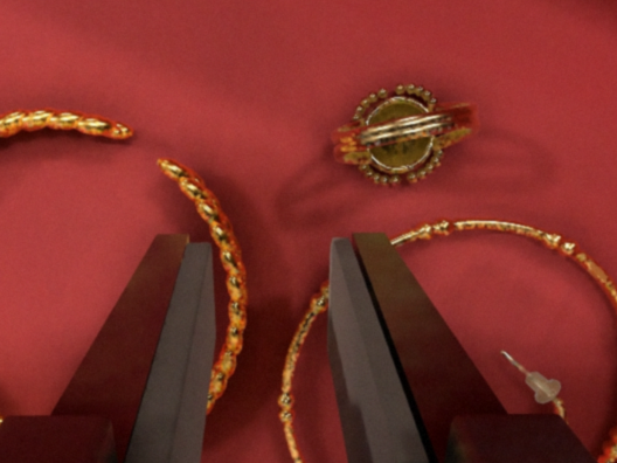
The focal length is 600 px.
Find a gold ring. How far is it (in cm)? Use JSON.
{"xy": [399, 133], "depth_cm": 7.3}
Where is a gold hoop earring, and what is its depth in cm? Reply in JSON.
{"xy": [542, 385], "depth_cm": 10.1}
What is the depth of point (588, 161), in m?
0.10
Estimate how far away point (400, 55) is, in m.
0.09
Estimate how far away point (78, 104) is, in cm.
9.4
